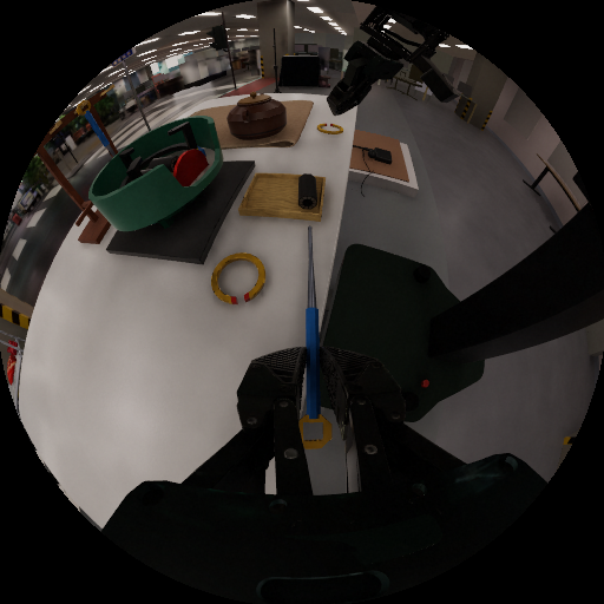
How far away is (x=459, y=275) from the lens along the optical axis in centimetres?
111.1

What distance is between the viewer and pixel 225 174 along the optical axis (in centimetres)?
25.7

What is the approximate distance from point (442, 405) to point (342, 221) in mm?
1218

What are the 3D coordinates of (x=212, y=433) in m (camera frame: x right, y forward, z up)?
(-0.080, 0.152, -0.118)

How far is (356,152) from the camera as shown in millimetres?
1405

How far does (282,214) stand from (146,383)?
240mm

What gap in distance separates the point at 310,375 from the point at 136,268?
251 millimetres

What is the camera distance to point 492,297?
36.5cm

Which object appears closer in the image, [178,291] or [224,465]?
[224,465]

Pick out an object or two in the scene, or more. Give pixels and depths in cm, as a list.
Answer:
- kettle (255, 115): 25.5 cm
- trivet (136, 164): 13.1 cm
- utensil (314, 358): 14.8 cm
- tray (276, 189): 25.0 cm
- peg stand (96, 229): 22.9 cm
- ring (260, 286): 19.7 cm

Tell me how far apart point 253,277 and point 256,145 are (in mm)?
276

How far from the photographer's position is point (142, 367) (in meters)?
0.170

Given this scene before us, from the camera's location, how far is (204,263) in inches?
8.41

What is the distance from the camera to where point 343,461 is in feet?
2.498

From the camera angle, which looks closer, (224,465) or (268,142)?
(224,465)

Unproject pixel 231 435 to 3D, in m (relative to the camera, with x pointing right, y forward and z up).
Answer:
(-0.062, 0.152, -0.118)

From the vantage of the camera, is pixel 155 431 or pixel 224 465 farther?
pixel 155 431

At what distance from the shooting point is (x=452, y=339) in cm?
50.6
